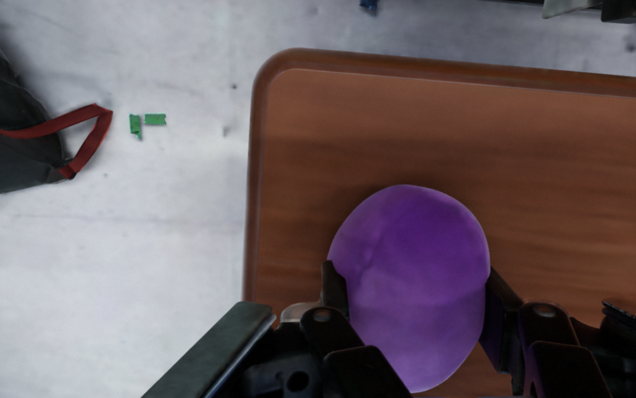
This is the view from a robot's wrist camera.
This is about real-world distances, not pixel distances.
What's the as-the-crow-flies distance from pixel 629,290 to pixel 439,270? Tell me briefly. ~0.114 metres
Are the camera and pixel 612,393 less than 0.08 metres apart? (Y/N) N
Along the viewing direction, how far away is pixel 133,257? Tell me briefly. 1.015 metres.
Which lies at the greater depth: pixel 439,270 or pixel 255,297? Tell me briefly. Pixel 255,297 is further away.
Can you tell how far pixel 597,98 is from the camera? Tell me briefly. Maybe 0.179 metres.
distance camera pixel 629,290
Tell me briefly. Pixel 629,290 sits about 0.201 metres away.
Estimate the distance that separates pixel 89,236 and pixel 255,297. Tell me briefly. The distance is about 0.918 metres.
